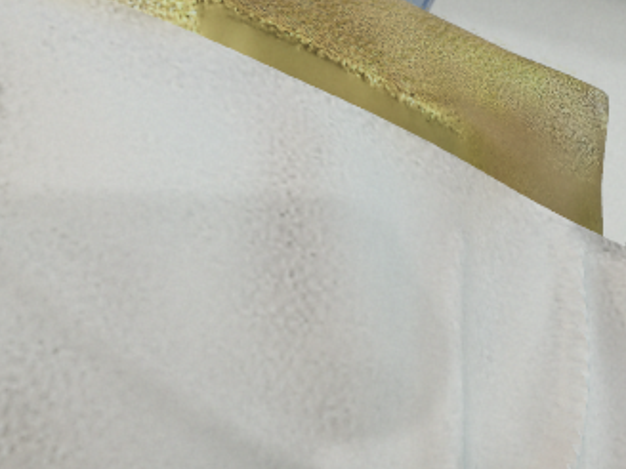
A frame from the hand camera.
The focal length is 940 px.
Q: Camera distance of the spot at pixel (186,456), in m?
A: Around 0.093 m.
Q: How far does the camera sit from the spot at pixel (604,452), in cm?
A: Roughly 12.1 cm.
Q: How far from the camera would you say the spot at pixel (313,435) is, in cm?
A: I'd say 9.9 cm.
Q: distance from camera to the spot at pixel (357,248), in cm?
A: Looks like 10.6 cm.
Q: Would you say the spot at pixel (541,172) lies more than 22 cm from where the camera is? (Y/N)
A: N
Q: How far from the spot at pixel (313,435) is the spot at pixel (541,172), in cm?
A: 7.4 cm or so.
